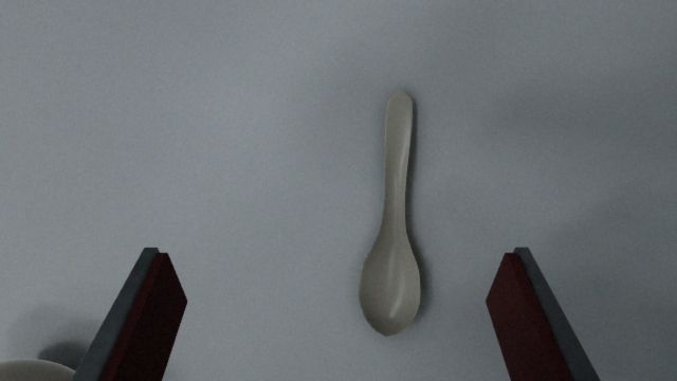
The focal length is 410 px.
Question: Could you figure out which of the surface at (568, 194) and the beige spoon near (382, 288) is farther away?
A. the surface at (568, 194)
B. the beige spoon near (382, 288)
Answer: B

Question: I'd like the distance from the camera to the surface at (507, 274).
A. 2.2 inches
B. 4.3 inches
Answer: B

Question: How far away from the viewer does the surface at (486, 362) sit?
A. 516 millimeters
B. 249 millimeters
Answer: B

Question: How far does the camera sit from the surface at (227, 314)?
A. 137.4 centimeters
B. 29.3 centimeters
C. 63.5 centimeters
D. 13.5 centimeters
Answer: B

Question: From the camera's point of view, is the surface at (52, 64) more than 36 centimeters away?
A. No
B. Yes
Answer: A

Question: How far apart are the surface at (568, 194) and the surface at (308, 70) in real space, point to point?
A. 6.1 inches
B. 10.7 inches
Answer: A

